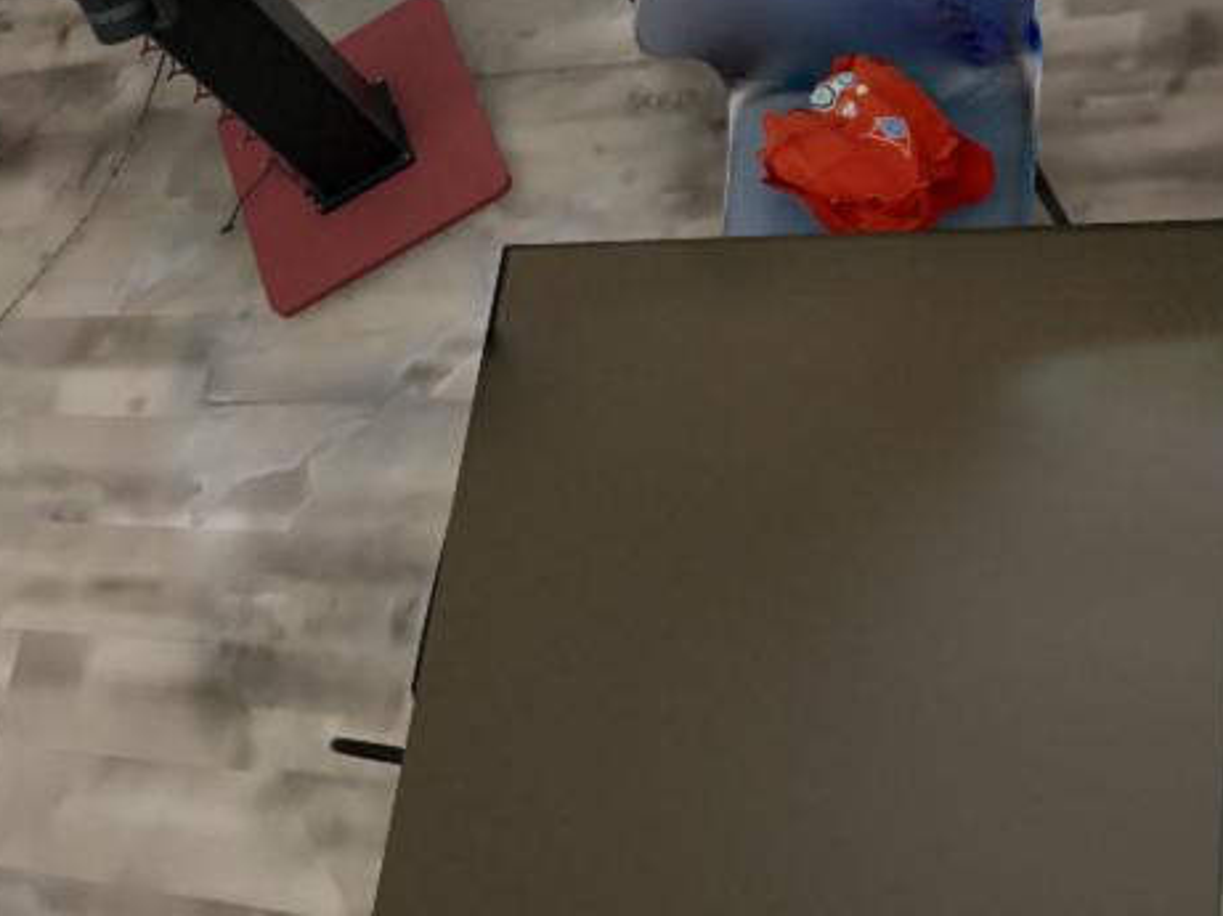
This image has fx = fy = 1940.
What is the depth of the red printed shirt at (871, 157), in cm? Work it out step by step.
Actual span ~ 20.9 cm
Edges: (816, 220), (927, 95)
Span in pixels = sqrt((927 - 816)**2 + (220 - 95)**2) = 167 px
Depth = focal length * actual span / span in pixels = 1940 * 20.9 / 167 = 242.8 cm
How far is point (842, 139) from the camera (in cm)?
229.1
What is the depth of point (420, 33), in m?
3.370
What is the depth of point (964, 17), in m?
2.338
